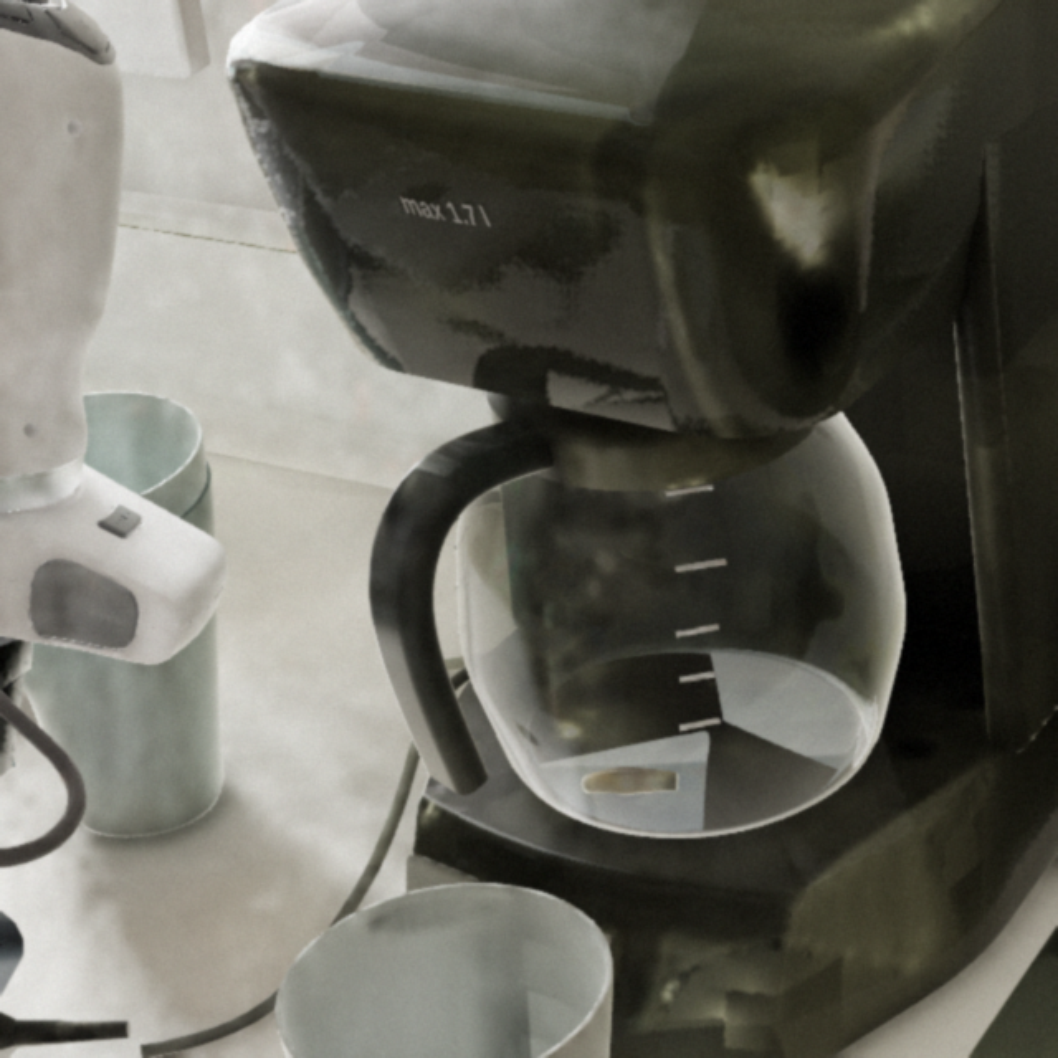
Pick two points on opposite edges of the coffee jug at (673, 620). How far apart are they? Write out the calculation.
Actual size ≈ 17.2 cm
Edge pixels: (368, 603), (904, 633)
Apparent size = √((904 − 368)² + (633 − 603)²) = 537 px
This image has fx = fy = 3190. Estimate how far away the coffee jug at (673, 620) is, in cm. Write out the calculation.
Distance from the camera = focal length × actual size / apparent size = 3190 × 17.2 / 537 = 102.2 cm
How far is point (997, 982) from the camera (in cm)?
102.0
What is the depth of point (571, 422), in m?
0.947
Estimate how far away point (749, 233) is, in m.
0.842
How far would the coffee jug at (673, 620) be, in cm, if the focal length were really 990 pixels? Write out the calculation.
Distance from the camera = focal length × actual size / apparent size = 990 × 17.2 / 537 = 31.7 cm
